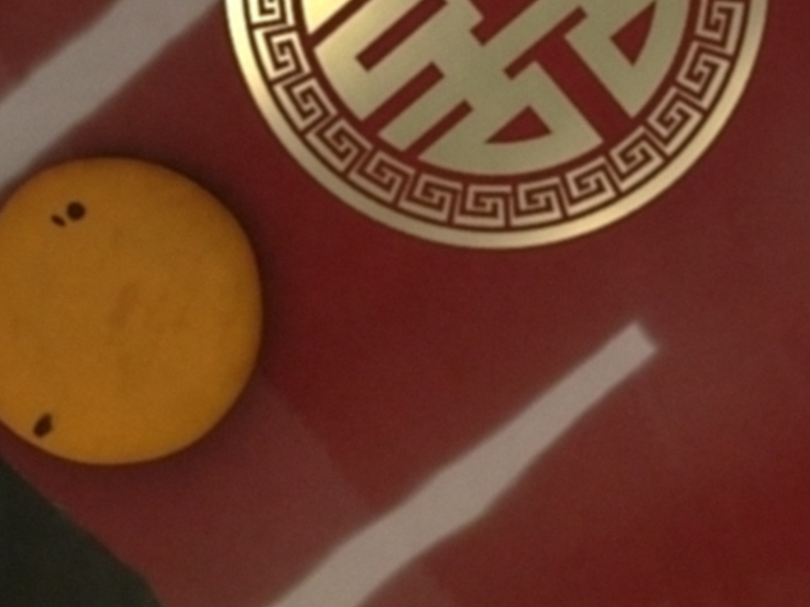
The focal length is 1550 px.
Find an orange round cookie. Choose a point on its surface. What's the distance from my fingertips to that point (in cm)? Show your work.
Where the fingertips would meet: pixel (584, 597), depth ≈ 10.3 cm
Orange round cookie: pixel (93, 269), depth ≈ 20.4 cm
Ahead = object depth − fingertip depth = 20.4 − 10.3 = 10.1 cm
Right of the fingertips ≈ -5.6 cm
Down from the fingertips ≈ -1.8 cm
Straight-line distance = √(ahead² + right² + down²) = √(10.1² + (-5.6)² + (-1.8)²) = 11.7 cm
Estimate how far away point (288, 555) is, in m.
0.22
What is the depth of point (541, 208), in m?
0.21
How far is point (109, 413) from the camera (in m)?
0.21
